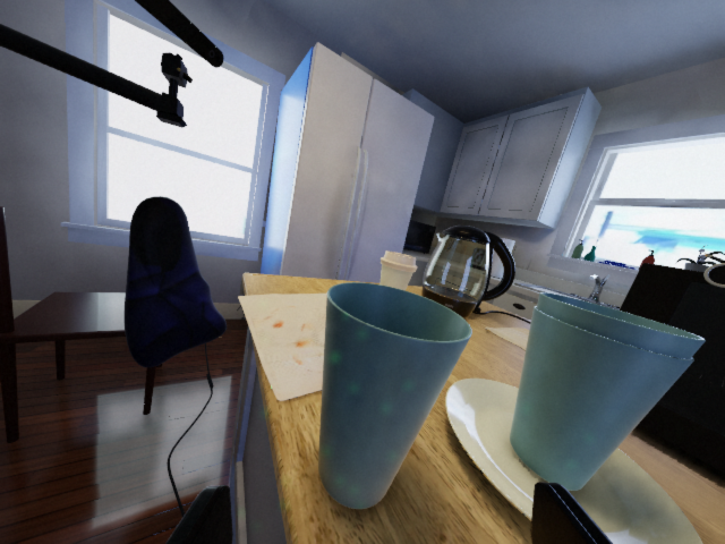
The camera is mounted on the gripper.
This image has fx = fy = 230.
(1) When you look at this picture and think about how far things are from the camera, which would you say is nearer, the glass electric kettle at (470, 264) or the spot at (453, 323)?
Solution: The spot at (453, 323).
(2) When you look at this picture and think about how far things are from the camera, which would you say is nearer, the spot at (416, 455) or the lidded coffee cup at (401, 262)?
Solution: The spot at (416, 455).
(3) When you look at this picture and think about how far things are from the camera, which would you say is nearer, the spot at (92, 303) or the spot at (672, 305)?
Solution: The spot at (672, 305).
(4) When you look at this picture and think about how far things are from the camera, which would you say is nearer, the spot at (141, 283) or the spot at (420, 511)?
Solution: The spot at (420, 511).
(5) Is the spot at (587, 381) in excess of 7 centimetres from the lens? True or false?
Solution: True.
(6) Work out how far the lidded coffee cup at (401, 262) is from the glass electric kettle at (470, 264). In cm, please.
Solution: 17.0 centimetres.
